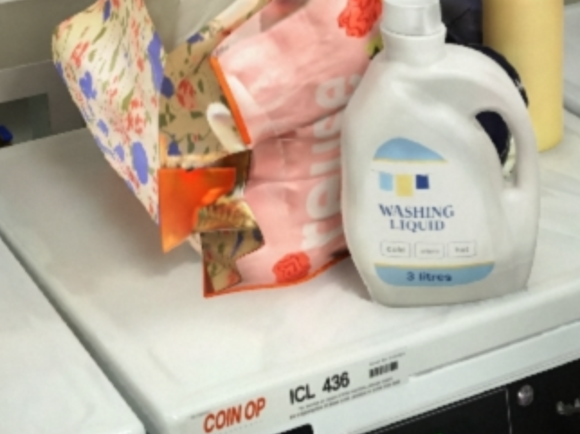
Find the depth of point [134, 69]. Measure in m. Reply in plain English.
Answer:
Looking through the camera, point [134, 69] is about 1.7 meters away.
Give me the depth of point [285, 38]. Measure in m. Reply in plain English.
Answer:
Point [285, 38] appears at a camera distance of 1.6 meters.
How far from the camera would you say the white laundry detergent jug at [424, 162] is, in m? Reply in plain English.
Answer:
The white laundry detergent jug at [424, 162] appears at a camera distance of 1.6 meters.
How far from the camera would you say point [143, 56] is, in m? Reply in plain English.
Answer:
Looking through the camera, point [143, 56] is about 1.7 meters away.
Determine whether point [366, 54] is positioned at a distance of less than 0.79 meters from the camera.
Answer:
No.
